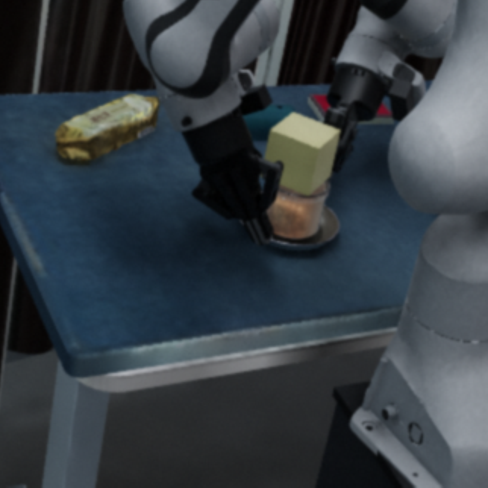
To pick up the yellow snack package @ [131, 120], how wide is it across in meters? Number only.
0.07
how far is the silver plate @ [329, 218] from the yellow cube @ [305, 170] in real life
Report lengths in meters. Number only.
0.12
